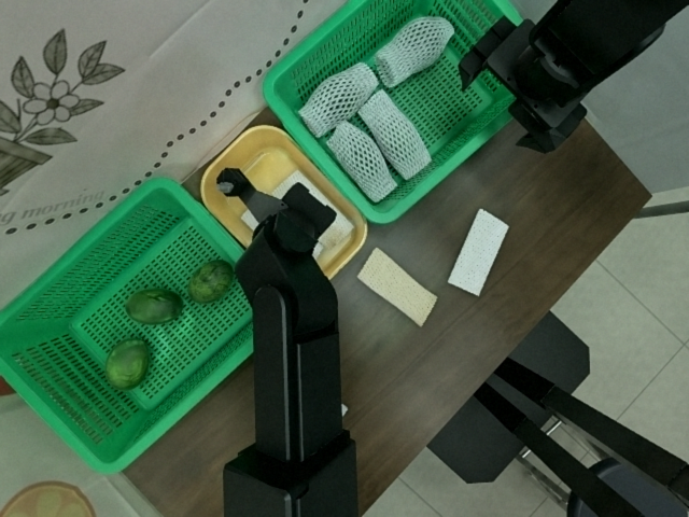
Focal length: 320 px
> Which is closest to the camera between the green avocado at [163, 312] and point [604, 288]? Reply in plain English.
That's the green avocado at [163, 312].
> Which is closest to the camera between point [683, 265] and point [420, 194]? Reply in plain English.
That's point [420, 194].
> Which is closest to the camera between the green basket at [125, 447] and point [172, 493]? Reply in plain English.
That's the green basket at [125, 447].
> Which is closest to the camera between point [500, 441] and point [440, 46]? Reply in plain English.
That's point [440, 46].
